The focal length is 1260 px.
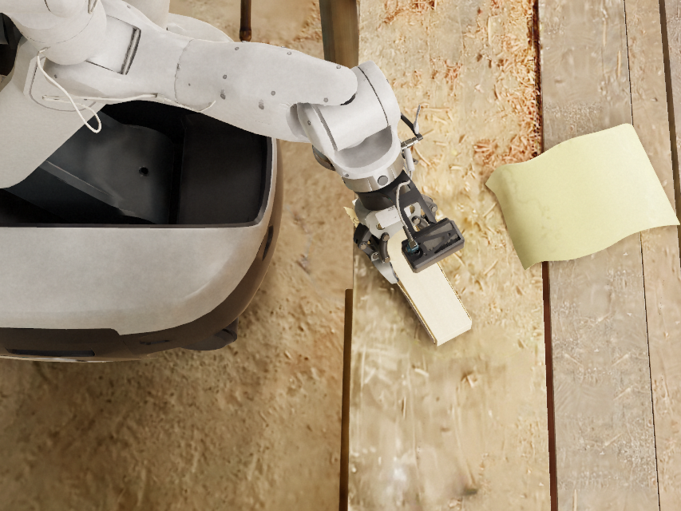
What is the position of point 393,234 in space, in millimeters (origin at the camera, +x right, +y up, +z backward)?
(63, 25, -1518)

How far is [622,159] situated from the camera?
1.61 m

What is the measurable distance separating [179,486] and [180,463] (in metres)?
0.04

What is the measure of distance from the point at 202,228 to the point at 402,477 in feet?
2.35

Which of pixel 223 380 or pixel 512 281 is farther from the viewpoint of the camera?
pixel 223 380

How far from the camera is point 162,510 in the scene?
2.23 metres

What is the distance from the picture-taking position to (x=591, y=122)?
1.67 m

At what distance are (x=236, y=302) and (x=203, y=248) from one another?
0.465ft

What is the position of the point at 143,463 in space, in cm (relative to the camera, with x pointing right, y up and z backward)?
(-35.6, -37.5, -226.9)

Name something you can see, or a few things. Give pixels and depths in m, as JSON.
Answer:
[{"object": "yellow-green curved sheet", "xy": [592, 170], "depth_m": 1.600}]

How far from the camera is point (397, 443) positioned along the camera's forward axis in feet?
4.99

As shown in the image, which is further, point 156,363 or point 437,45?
point 156,363

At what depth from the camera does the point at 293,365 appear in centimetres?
233.4

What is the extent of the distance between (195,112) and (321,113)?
924 millimetres

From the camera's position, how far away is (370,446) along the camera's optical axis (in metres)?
1.52

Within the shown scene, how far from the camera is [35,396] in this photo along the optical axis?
2336mm

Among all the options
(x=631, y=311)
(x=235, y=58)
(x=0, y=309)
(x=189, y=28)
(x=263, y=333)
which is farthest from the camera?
(x=263, y=333)

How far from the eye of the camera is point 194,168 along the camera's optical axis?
223.9 cm
